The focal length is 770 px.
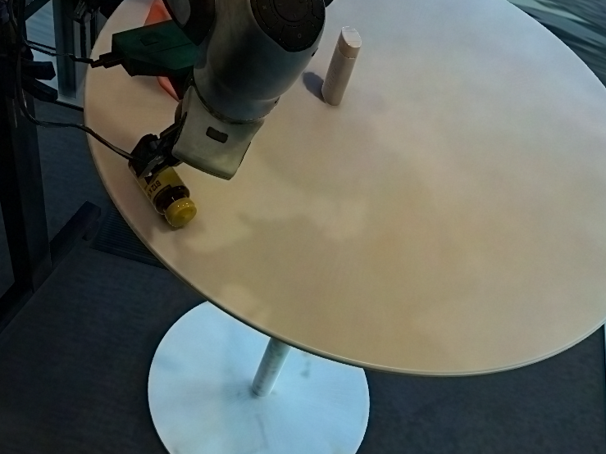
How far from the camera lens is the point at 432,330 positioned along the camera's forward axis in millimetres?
982

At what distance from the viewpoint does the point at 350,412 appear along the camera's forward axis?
2034 mm

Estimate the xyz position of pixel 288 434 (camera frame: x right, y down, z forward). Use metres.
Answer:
(-0.038, 0.535, 1.958)

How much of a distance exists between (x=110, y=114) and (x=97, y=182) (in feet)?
4.225

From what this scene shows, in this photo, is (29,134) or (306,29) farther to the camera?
(29,134)

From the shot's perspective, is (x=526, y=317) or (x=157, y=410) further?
(x=157, y=410)

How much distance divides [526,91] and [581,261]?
0.353 meters

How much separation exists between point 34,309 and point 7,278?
0.410 feet

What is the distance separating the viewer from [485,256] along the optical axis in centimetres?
107.9

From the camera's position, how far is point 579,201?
1.190 meters

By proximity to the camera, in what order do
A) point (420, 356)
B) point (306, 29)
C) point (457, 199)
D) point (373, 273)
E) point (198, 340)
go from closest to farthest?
point (306, 29) < point (420, 356) < point (373, 273) < point (457, 199) < point (198, 340)

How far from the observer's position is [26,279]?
190.0 cm

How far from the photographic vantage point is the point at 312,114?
117.3 cm

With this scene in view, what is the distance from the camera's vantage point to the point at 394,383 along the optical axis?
6.976 feet

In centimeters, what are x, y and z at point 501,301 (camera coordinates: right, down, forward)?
(26.7, 10.0, 103.7)

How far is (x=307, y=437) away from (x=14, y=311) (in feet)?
2.658

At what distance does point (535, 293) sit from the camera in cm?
105.8
